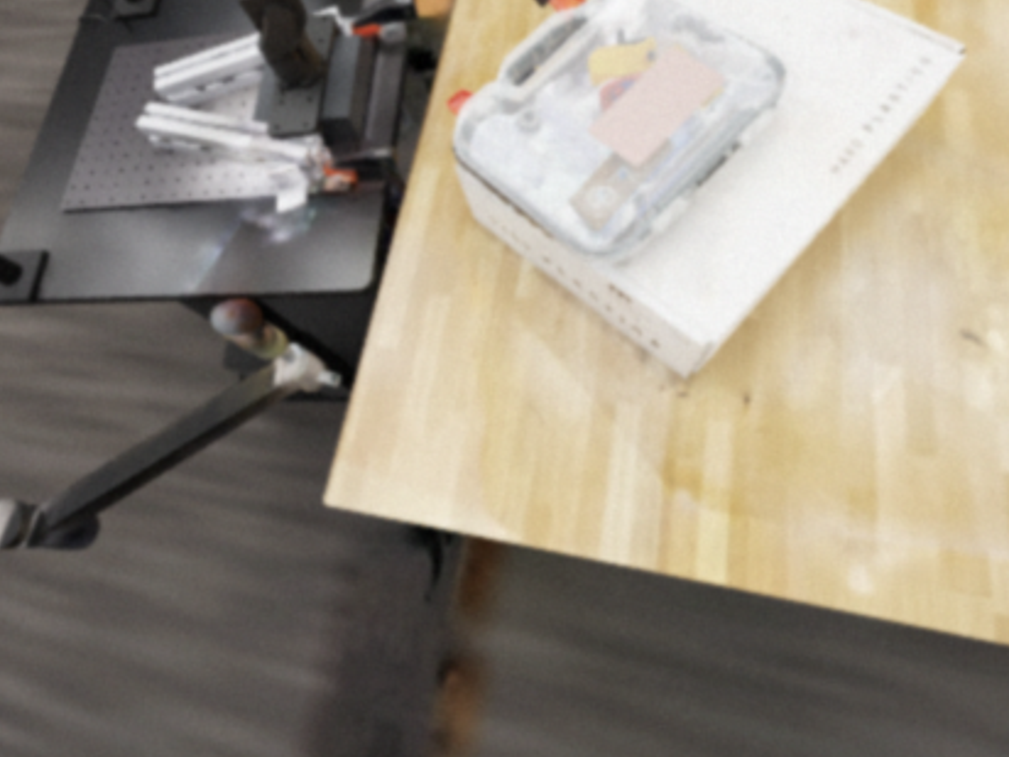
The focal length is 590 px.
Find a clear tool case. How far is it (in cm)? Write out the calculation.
Pixel: (652, 121)
Edges: (514, 207), (714, 3)
Size in pixels = sqrt((714 - 514)^2 + (207 - 3)^2) = 286 px
Physical size ≈ 27.5 cm
Distance = focal length * physical size / size in pixels = 590 * 27.5 / 286 = 56.7 cm
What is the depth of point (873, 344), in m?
0.620
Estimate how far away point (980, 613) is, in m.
0.527
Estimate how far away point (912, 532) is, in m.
0.557
